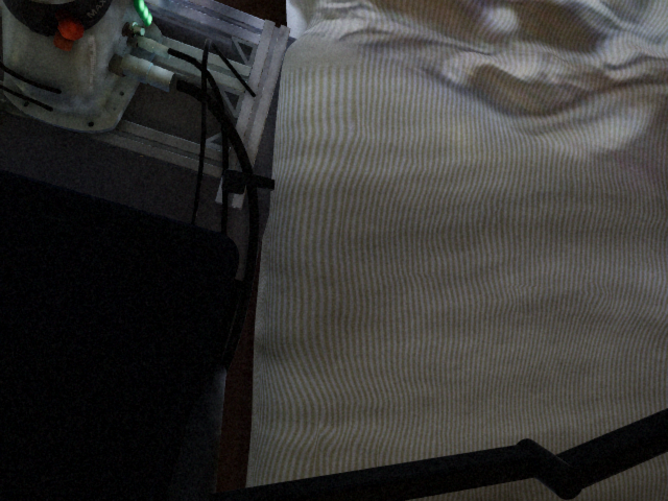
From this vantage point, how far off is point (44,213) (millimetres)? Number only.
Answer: 493
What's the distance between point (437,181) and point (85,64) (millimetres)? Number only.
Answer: 455
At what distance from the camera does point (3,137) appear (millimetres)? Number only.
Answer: 636
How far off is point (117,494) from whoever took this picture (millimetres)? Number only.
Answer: 512
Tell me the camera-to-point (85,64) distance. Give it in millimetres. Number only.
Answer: 541
